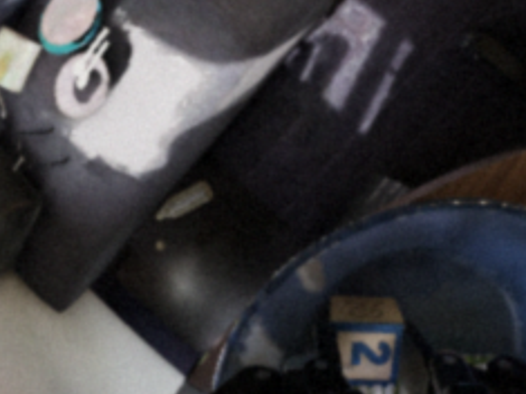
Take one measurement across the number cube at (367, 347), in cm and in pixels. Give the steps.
True size ≈ 4.0 cm
Endpoints: (367, 297), (367, 386)
Size in the image = 386 - 297 = 89 px
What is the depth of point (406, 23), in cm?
109.0
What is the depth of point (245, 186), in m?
1.259
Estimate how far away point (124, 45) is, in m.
0.775
